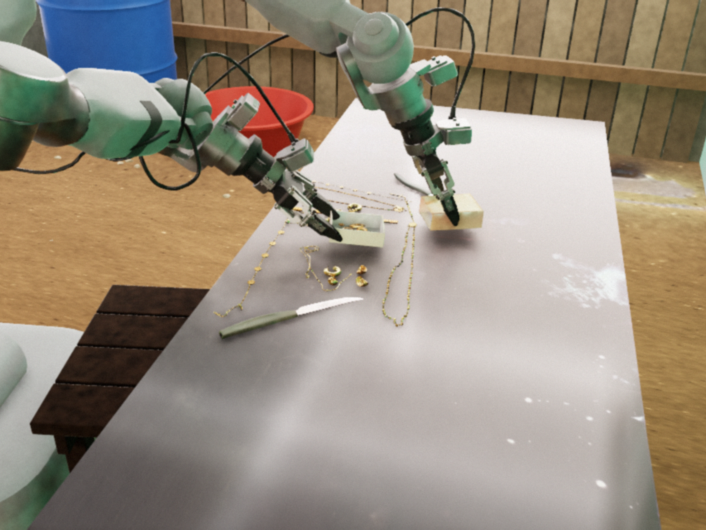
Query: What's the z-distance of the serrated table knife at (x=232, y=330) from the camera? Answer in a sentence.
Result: Along the camera's viewing axis, the serrated table knife at (x=232, y=330) is 97.9 centimetres out.
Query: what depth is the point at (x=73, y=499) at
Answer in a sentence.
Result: The distance between the lens and the point at (x=73, y=499) is 73.9 centimetres.
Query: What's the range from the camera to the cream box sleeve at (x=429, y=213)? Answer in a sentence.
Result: Judging by eye, the cream box sleeve at (x=429, y=213) is 126.4 centimetres from the camera.
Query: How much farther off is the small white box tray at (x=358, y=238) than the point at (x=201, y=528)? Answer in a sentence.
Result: From the viewpoint, the small white box tray at (x=358, y=238) is farther than the point at (x=201, y=528) by approximately 44.4 centimetres.
